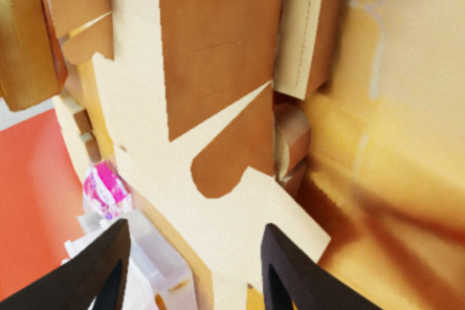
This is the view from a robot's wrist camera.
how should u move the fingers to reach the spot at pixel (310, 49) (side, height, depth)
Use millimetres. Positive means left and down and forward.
-41, -63, +27
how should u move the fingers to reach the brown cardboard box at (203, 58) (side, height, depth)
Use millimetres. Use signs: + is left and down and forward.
-2, -61, +15
